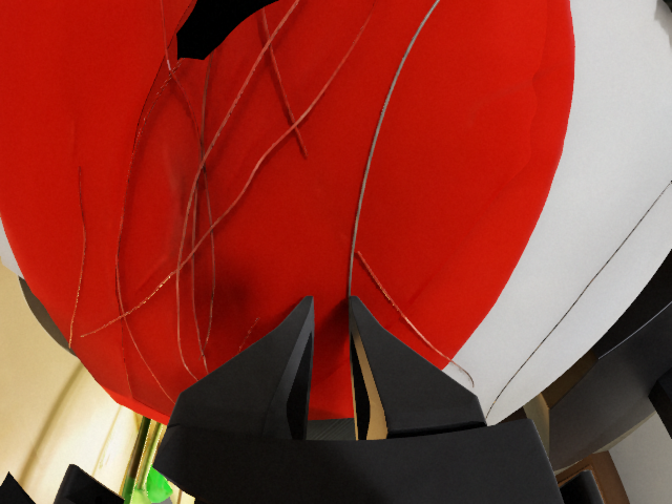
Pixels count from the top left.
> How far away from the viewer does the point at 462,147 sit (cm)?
9.3 cm
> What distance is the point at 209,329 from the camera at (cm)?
13.3 cm
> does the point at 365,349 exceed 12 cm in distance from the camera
no
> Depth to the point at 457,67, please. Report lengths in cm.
7.9 cm
